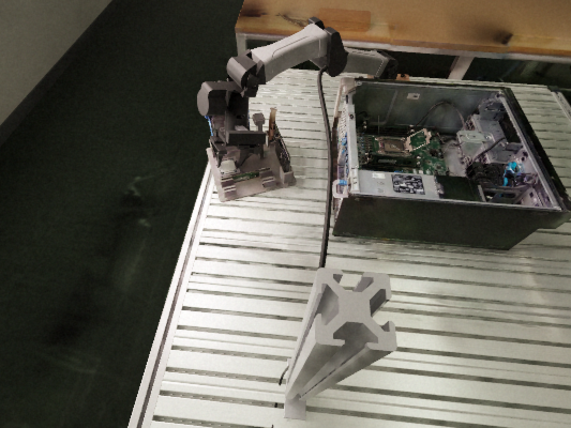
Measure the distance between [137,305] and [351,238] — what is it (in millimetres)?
1201

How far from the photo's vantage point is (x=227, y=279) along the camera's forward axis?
702mm

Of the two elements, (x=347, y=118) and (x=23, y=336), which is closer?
(x=347, y=118)

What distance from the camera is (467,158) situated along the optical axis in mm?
892

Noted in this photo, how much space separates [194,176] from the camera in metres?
1.948

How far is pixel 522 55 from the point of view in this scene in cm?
150.4

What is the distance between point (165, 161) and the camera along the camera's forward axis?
2.011 meters

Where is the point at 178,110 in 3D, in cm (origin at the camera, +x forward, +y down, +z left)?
(229.6, -77.8, 81.1)

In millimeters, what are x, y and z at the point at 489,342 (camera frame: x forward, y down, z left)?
(646, 268, -421)

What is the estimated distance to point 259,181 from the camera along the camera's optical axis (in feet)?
2.813

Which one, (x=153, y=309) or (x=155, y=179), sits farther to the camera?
(x=155, y=179)

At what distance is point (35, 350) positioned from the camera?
1.357m

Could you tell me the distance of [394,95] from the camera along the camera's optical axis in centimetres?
88.9

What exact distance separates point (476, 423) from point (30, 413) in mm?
1594

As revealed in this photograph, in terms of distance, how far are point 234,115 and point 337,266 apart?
44.2 centimetres

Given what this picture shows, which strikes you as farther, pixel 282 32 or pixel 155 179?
pixel 155 179

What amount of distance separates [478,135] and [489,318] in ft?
1.557
